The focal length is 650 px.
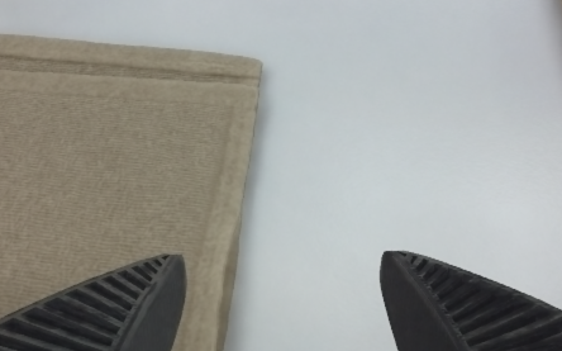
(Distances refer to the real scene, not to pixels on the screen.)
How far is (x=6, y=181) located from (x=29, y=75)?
0.246 ft

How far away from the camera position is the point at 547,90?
0.35m

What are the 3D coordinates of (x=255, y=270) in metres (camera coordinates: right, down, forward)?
(-0.011, 0.040, 0.274)

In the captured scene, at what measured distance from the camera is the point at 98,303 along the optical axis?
0.12 metres

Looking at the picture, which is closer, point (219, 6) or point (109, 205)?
point (109, 205)

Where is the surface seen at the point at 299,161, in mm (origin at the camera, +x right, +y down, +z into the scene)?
(9, -7, 315)

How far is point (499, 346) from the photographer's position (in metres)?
0.10

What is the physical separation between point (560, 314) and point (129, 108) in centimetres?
25.4

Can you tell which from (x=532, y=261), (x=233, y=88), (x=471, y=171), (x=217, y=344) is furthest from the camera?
(x=233, y=88)

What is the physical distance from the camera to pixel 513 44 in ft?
1.25

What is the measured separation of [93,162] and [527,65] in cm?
24.1

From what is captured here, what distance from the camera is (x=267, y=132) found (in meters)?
0.33

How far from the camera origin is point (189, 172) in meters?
0.30

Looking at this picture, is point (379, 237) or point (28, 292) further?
point (379, 237)

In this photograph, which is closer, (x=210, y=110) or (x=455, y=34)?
(x=210, y=110)

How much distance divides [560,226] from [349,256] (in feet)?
0.32

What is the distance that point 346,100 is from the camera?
0.34 meters

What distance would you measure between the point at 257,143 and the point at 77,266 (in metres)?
0.11

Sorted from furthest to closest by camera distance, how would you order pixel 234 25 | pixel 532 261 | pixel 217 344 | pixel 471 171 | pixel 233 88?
pixel 234 25 → pixel 233 88 → pixel 471 171 → pixel 532 261 → pixel 217 344

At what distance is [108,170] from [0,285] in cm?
6.9

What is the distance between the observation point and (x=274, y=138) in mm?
325

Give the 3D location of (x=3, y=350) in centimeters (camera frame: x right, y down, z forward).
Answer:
(-4.3, 2.7, 10.0)

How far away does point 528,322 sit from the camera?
11.3 centimetres
